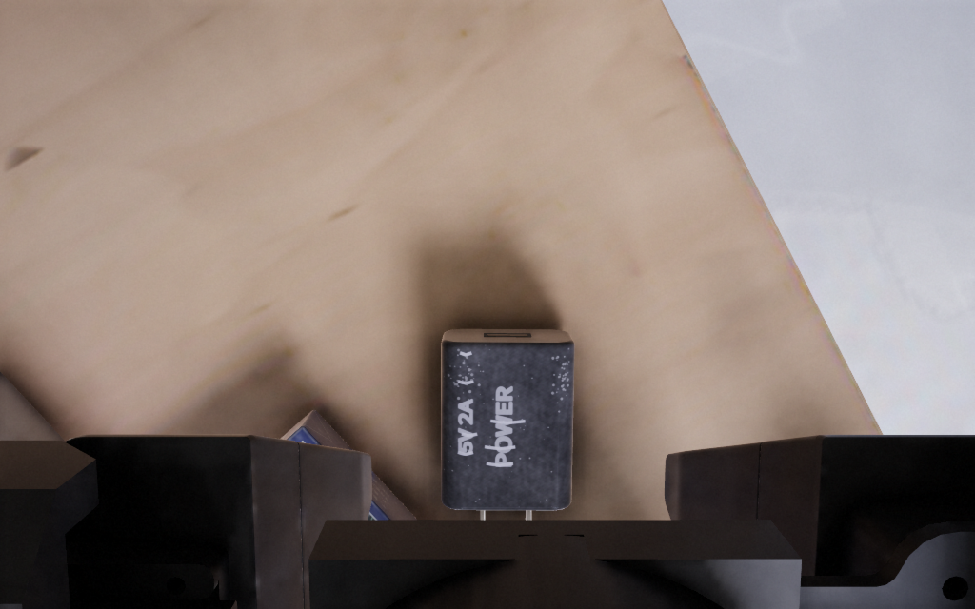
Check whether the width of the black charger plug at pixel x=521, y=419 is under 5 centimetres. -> yes
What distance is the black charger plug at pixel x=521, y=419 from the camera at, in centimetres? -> 24.0 centimetres from the camera.
